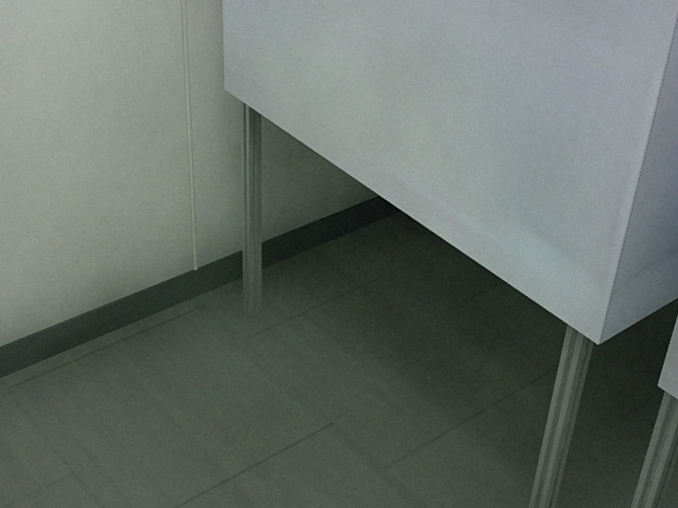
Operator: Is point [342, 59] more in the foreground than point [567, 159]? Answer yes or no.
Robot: no
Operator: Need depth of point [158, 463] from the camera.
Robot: roughly 2.49 m
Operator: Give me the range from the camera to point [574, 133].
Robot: roughly 1.72 m
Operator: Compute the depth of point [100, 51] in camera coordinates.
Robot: roughly 2.46 m
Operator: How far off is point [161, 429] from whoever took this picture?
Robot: roughly 2.59 m
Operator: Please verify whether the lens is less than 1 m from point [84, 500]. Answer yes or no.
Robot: no
